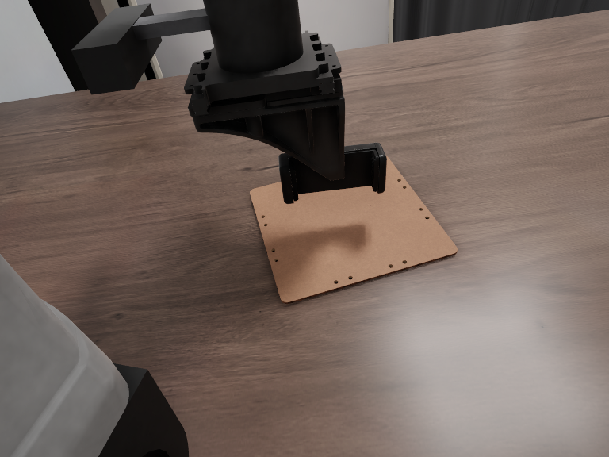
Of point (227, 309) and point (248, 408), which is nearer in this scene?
point (248, 408)

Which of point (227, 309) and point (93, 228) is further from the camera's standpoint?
point (93, 228)

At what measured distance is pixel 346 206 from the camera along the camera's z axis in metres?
0.391

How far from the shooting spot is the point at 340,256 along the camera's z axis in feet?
1.139

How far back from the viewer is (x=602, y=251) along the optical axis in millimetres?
325

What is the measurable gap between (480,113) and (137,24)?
15.04 inches

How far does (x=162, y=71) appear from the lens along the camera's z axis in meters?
1.280

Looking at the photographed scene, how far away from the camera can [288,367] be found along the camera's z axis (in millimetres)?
285

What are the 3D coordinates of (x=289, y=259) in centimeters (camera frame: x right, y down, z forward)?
(-1.2, 2.6, 35.2)

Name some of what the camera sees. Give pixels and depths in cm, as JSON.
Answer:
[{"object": "black bracket", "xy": [365, 170], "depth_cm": 33.8}]

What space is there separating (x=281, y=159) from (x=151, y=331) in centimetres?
16.5

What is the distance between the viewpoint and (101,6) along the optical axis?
4.787 ft

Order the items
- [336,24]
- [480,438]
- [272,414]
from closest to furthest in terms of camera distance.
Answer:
[480,438]
[272,414]
[336,24]

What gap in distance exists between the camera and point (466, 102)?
50.5cm

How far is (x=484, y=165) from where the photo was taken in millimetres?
416

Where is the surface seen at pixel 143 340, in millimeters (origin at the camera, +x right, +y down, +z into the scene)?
(-120, 84, 314)

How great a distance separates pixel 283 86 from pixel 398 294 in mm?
172

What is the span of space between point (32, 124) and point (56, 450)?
2.071 feet
